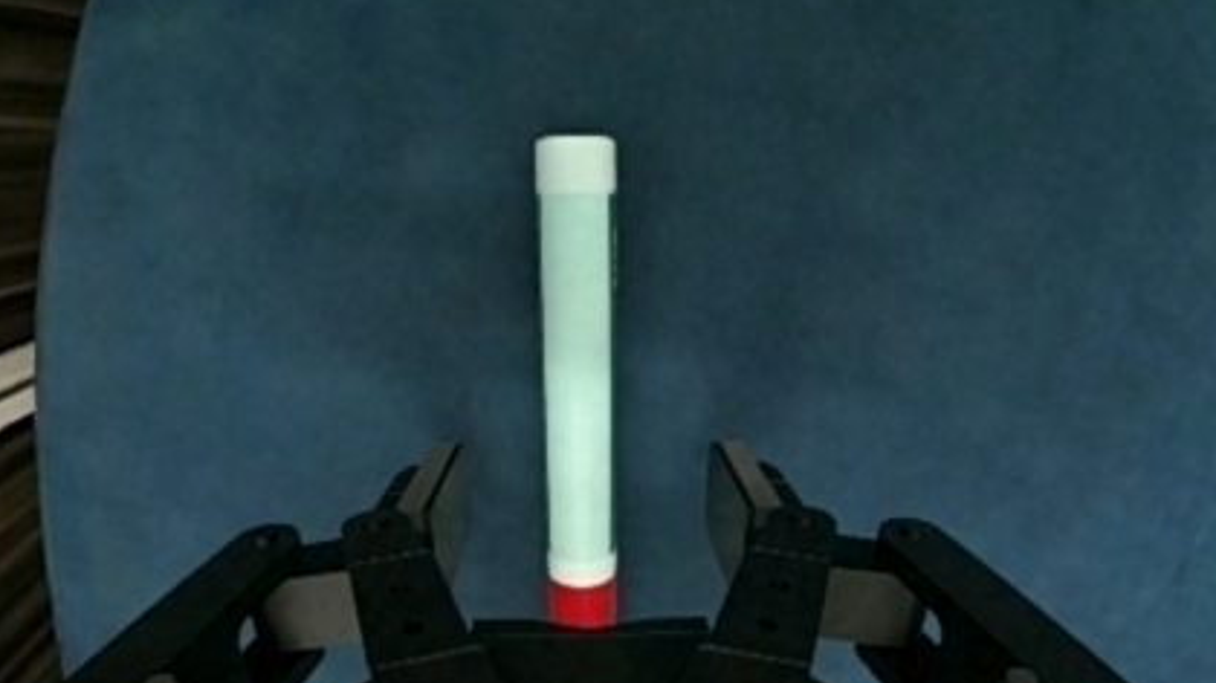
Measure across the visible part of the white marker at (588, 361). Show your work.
Actual size ≈ 1.6 cm
Edges: (541, 361), (615, 361)
Size in pixels = 615 - 541 = 74 px
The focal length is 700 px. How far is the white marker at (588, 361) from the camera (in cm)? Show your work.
Depth = focal length × actual size / size in pixels = 700 × 1.6 / 74 = 15.1 cm
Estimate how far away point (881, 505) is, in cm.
17.8
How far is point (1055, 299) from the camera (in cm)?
15.6
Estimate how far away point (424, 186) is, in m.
0.15
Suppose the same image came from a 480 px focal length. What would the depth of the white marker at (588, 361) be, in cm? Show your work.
Depth = focal length × actual size / size in pixels = 480 × 1.6 / 74 = 10.4 cm
